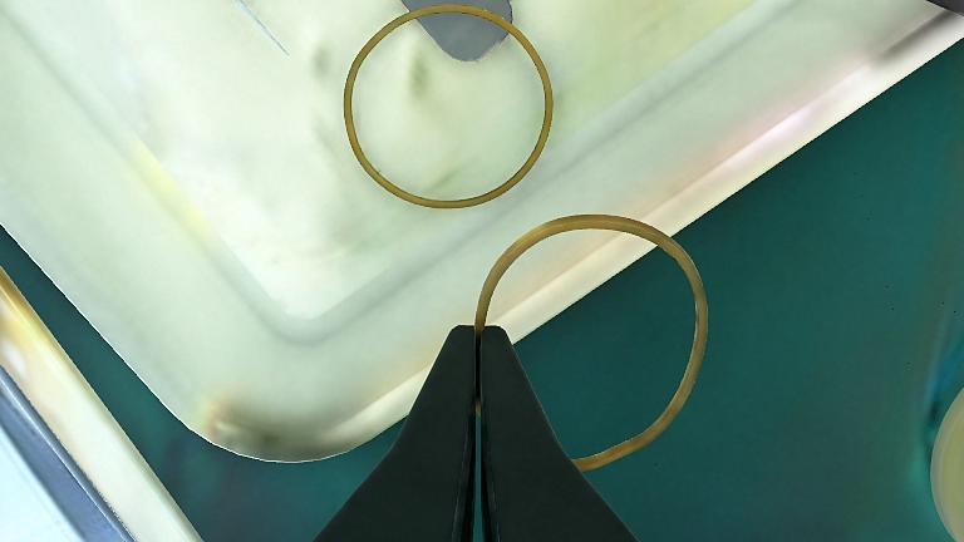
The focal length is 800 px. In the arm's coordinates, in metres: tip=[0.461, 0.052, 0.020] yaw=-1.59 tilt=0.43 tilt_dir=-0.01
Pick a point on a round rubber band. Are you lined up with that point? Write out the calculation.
Round rubber band: at (403, 18)
Spot straight below the gripper: (480, 251)
Error right in the image ≈ -0.015 m
Error up in the image ≈ 0.050 m
Image right, in the arm's axes = (cos(yaw), sin(yaw)) = (cos(-1.59), sin(-1.59)) = (-0.019, -1.000)
Image up, in the arm's axes = (-sin(yaw), cos(yaw)) = (1.000, -0.019)
Move = error right · image right + error up · image up = -0.015 · (-0.019, -1.000) + 0.050 · (1.000, -0.019) = (0.050, 0.014) m
Target = tip + move = (0.461, 0.052) + (0.050, 0.014) = (0.511, 0.066) m
Distance to move = √(0.050² + 0.014²) = 0.052 m
Lined up (within 0.02 m)? 0.052 ≥ 0.02, so no
